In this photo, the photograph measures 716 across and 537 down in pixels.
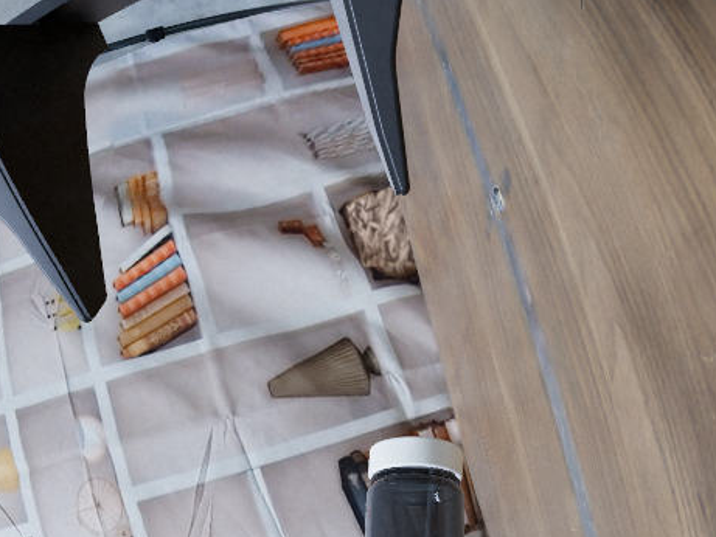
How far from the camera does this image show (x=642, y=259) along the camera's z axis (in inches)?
10.10

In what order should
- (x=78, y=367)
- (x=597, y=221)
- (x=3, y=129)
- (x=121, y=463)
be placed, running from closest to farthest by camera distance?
(x=3, y=129), (x=597, y=221), (x=121, y=463), (x=78, y=367)

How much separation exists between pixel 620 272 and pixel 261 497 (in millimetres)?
465

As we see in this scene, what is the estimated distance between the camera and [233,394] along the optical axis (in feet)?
2.00

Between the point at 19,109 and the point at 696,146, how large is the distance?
25.5cm

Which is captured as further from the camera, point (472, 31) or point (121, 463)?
point (121, 463)

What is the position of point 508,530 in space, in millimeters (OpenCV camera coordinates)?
(154, 275, 495)

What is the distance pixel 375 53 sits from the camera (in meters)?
0.10

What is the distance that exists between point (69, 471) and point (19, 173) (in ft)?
1.96

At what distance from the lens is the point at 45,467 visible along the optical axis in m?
0.56

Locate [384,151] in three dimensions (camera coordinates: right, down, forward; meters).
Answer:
(0.005, -0.024, 0.105)

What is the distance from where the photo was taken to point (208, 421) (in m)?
0.59

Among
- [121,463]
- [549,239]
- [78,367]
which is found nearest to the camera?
[549,239]

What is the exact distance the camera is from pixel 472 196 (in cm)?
47.5

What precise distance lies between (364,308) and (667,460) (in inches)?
18.05

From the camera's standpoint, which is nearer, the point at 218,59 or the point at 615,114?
the point at 615,114

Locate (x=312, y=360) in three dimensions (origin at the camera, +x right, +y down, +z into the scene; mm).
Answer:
(-56, 112, 642)

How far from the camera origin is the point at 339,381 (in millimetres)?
630

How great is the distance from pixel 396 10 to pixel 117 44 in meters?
0.92

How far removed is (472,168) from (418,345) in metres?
0.27

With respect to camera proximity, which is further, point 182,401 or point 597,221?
point 182,401

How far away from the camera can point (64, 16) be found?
142mm

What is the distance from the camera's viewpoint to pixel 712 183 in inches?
7.84
